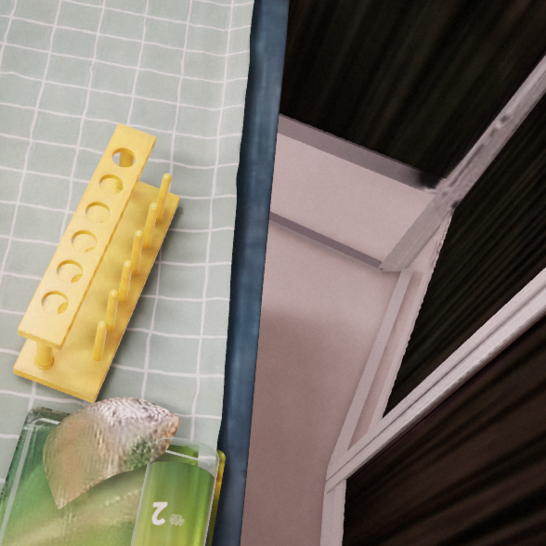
Measured from the camera, the yellow test tube rack at pixel (70, 324) is 0.68 m away.
From the yellow test tube rack at pixel (70, 324) to point (526, 141) it is 0.84 m.
Along the camera's viewing axis, point (115, 262) is 0.80 m out.
